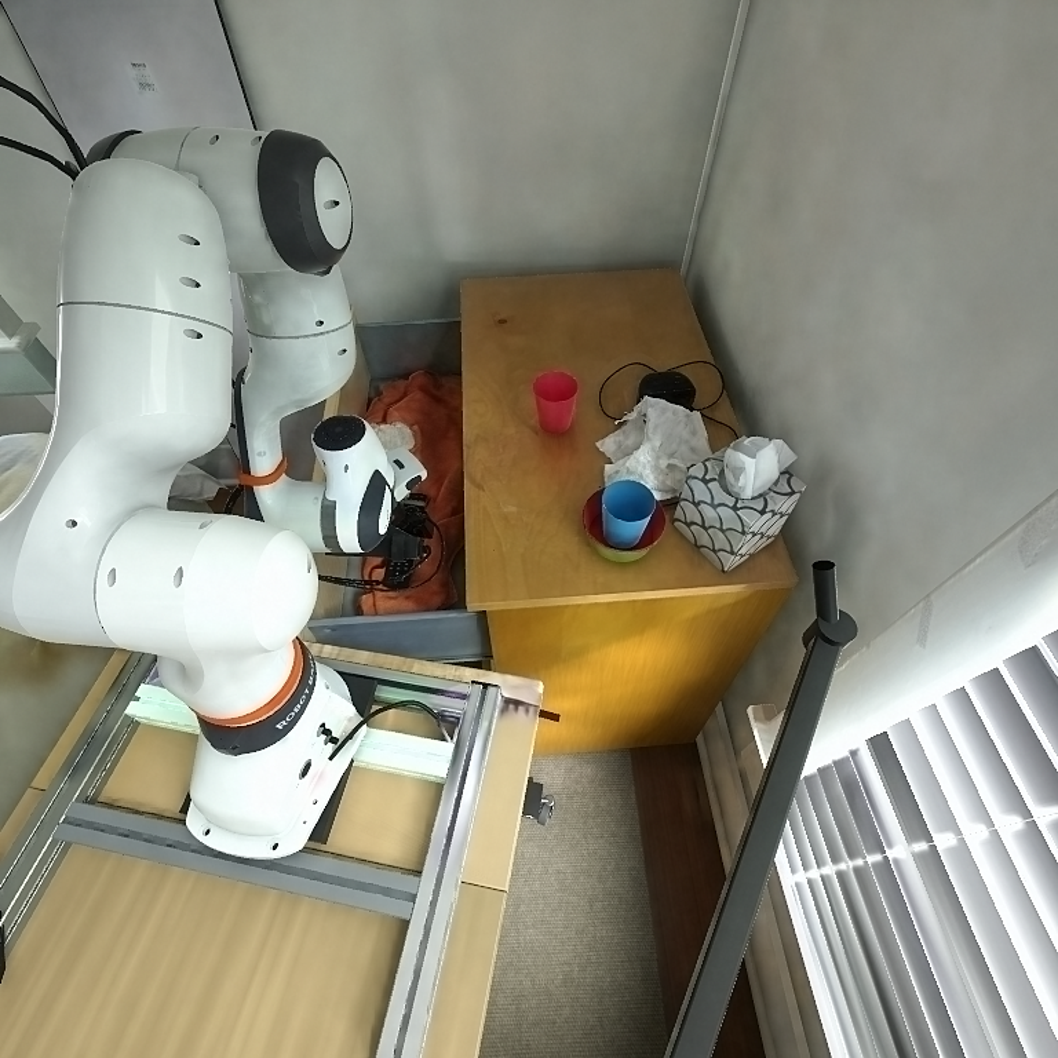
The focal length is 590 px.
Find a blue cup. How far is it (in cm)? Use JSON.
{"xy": [634, 502], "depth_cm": 88.4}
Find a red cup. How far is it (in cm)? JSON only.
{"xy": [551, 387], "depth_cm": 102.6}
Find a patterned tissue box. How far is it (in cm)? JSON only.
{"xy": [748, 477], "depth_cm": 75.3}
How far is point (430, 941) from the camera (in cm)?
60.9
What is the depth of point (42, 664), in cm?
102.1
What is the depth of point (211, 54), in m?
1.009
